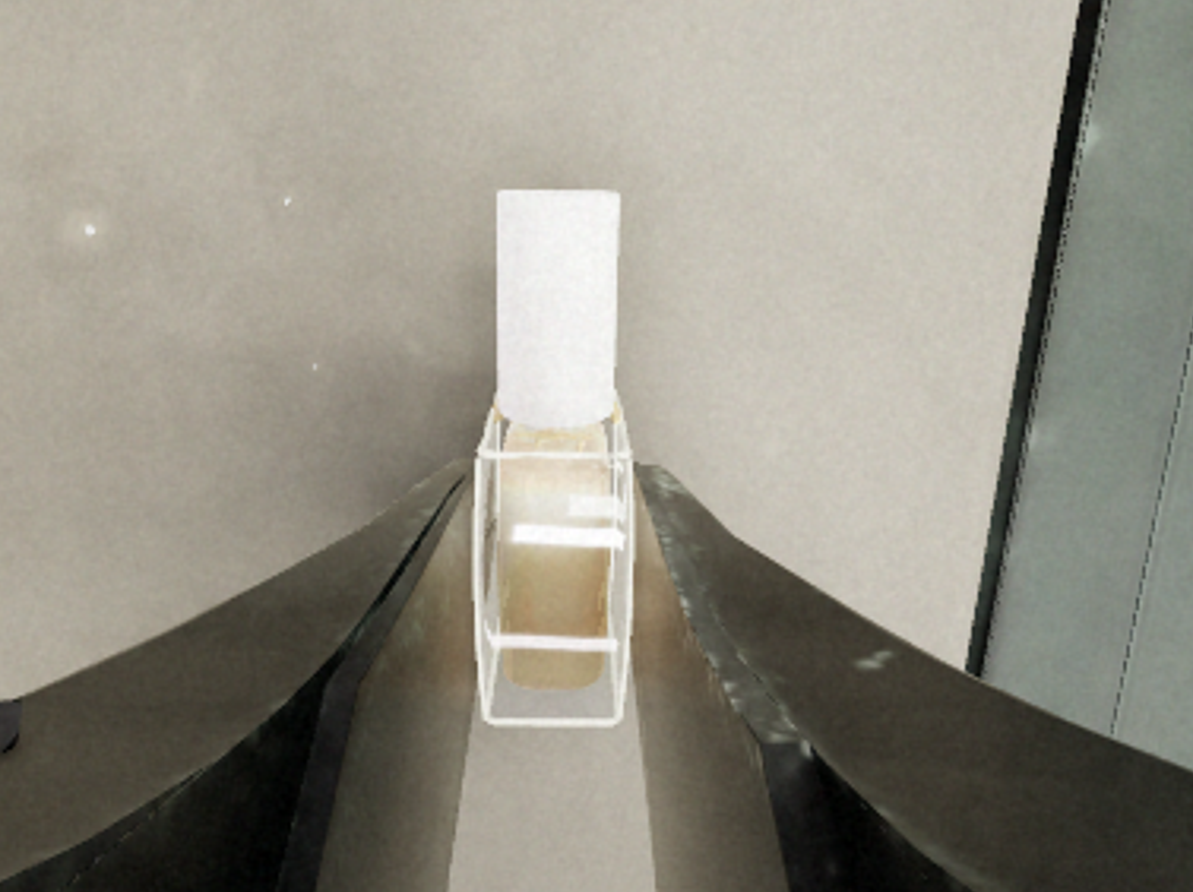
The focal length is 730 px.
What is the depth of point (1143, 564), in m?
0.135
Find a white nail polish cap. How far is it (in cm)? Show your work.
Position in the image: (577, 283)
Edges: (558, 190), (558, 427)
Apparent span = 427 − 190 = 237 px
Physical span ≈ 2.8 cm
Depth = focal length × physical span ÷ apparent span = 730 × 2.8 ÷ 237 = 8.6 cm
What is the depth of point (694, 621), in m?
0.050
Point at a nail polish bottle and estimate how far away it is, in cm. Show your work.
Position in the image: (574, 593)
Edges: (553, 427), (553, 724)
Apparent span = 724 − 427 = 297 px
Physical span ≈ 3.8 cm
Depth = focal length × physical span ÷ apparent span = 730 × 3.8 ÷ 297 = 9.3 cm
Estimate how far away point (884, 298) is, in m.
0.128
